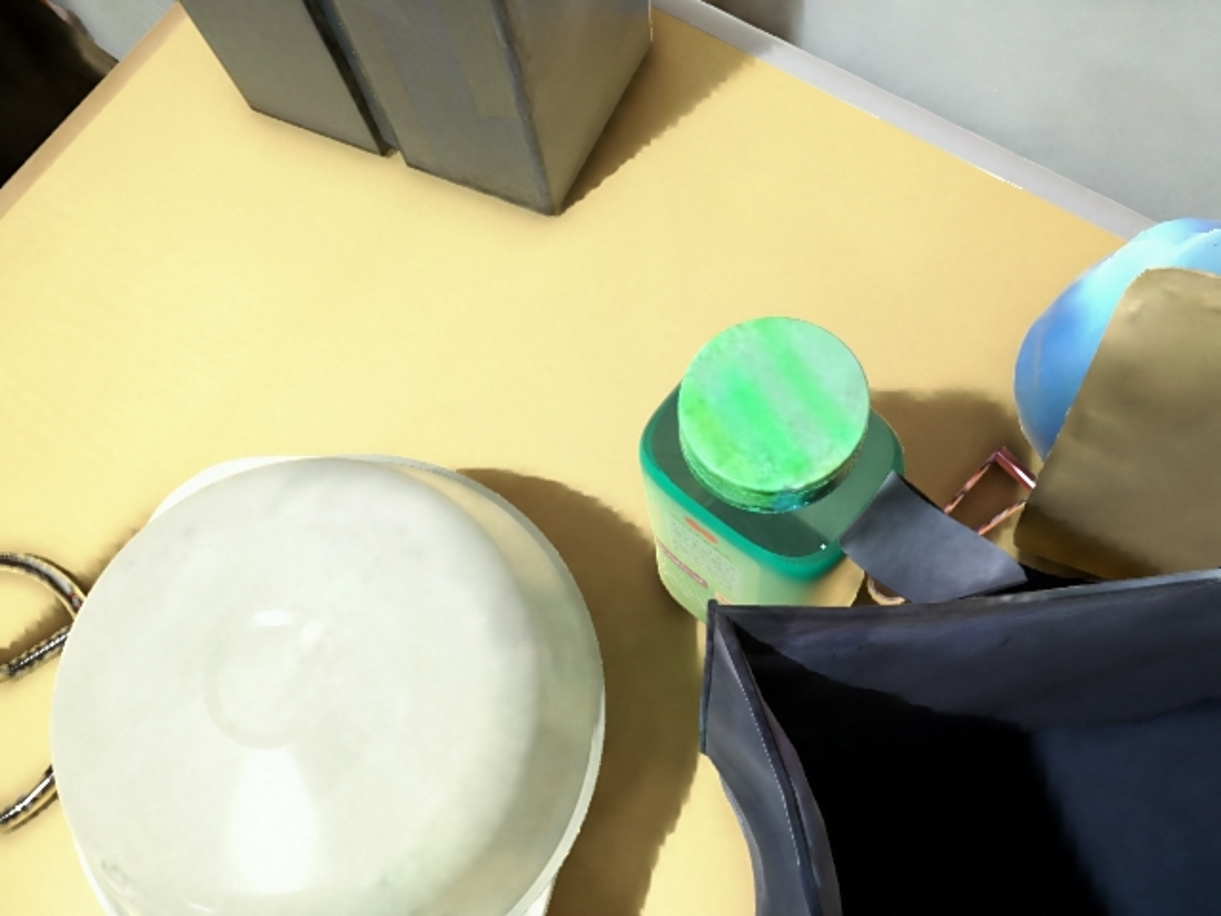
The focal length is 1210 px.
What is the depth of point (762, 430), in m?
0.359
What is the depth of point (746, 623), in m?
0.295
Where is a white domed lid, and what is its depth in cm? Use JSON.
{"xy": [357, 737], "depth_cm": 39.0}
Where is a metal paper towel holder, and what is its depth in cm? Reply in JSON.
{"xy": [6, 563], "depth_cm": 57.6}
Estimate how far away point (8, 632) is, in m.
0.574
